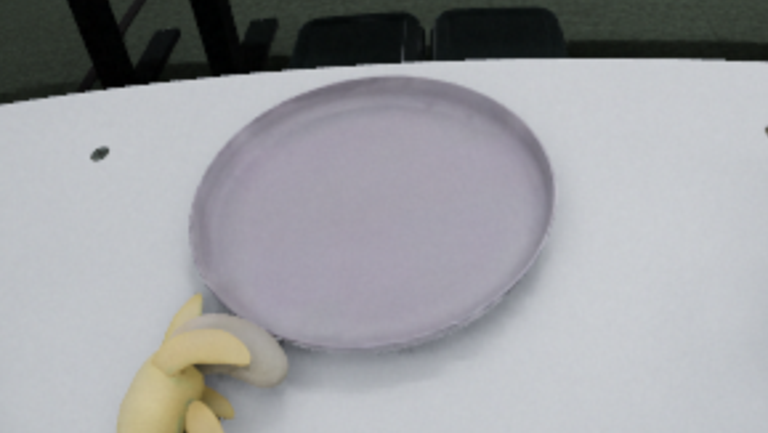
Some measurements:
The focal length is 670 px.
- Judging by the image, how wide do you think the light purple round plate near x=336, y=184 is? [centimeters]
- The light purple round plate near x=336, y=184: about 27 cm.
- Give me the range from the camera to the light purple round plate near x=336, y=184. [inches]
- Its depth is about 20 in.
